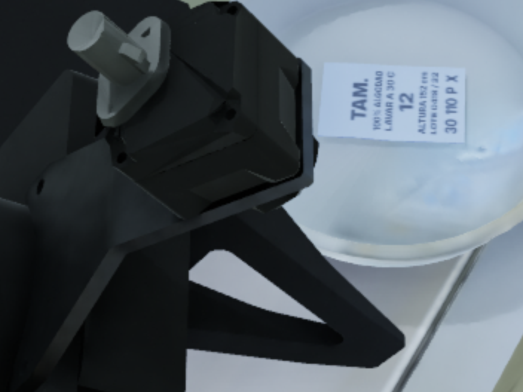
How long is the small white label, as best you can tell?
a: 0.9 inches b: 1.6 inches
b: 1.6 inches
